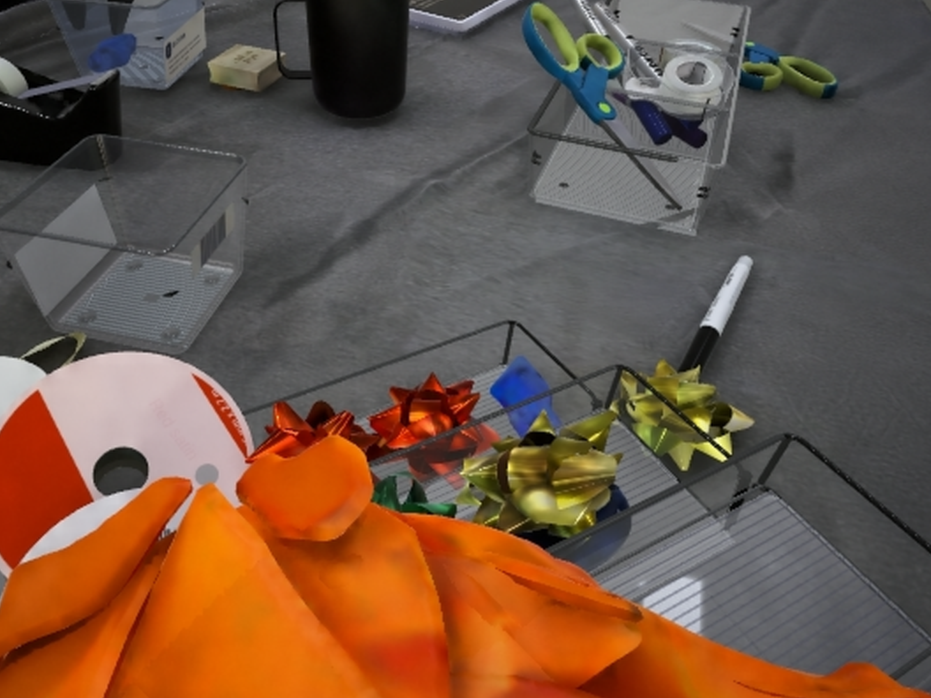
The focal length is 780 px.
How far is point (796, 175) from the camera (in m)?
0.594
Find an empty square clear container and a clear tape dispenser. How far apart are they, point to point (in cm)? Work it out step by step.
Empty square clear container: pixel (117, 247), depth ≈ 36.4 cm
Clear tape dispenser: pixel (686, 73), depth ≈ 61.0 cm
Offset across the image ≈ 38.1 cm
Depth offset = 61.0 - 36.4 = 24.6 cm
Total distance = √(offset across the image² + depth offset²) = √(38.1² + 24.6²) = 45.4 cm
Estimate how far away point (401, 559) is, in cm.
15.1
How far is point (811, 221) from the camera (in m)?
0.545
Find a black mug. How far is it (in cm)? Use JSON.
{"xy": [342, 55], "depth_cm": 60.2}
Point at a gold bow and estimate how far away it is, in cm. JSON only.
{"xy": [529, 473], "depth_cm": 27.5}
